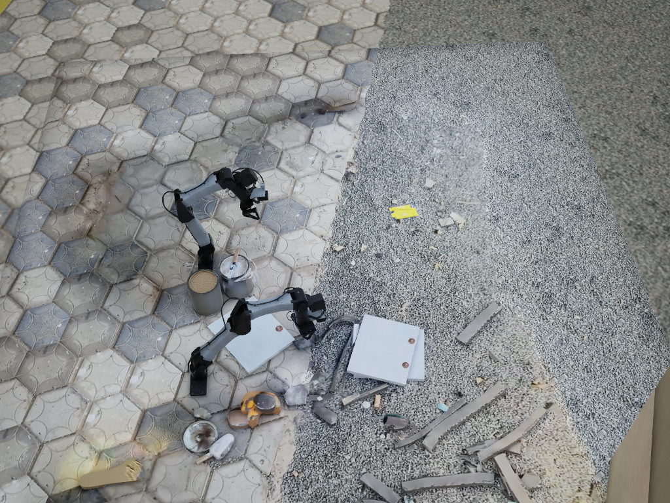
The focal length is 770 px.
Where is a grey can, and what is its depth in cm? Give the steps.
Position in the image: (200, 306)
Edge pixels: (190, 296), (220, 288)
Apparent span = √((220 − 190)² + (296 − 288)²) = 31 px
Actual span ≈ 13.6 cm
Depth = focal length × actual span ÷ apparent span = 770 × 13.6 ÷ 31 = 337.8 cm
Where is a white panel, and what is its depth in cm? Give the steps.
Position in the image: (387, 358)
Edge pixels: (355, 342), (412, 357)
Apparent span = √((412 − 355)² + (357 − 342)²) = 59 px
Actual span ≈ 25.5 cm
Depth = focal length × actual span ÷ apparent span = 770 × 25.5 ÷ 59 = 332.8 cm
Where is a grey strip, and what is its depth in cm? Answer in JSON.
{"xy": [491, 310], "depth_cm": 346.6}
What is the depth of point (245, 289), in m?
3.50
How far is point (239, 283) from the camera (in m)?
3.44
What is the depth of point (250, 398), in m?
3.14
